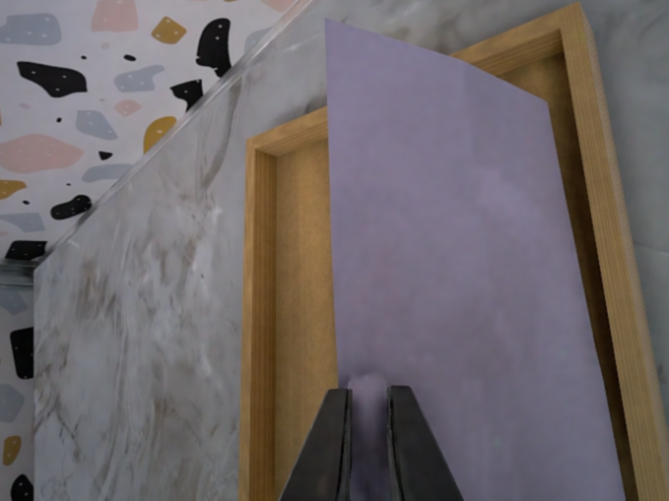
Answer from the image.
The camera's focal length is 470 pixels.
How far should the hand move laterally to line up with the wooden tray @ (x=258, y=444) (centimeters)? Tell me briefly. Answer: Best guess: 5.7 centimetres left.
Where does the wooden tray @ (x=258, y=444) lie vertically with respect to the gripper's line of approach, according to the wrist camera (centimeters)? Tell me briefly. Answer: Approximately 13.8 centimetres down.
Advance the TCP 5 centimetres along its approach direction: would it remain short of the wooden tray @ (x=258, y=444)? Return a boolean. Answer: True
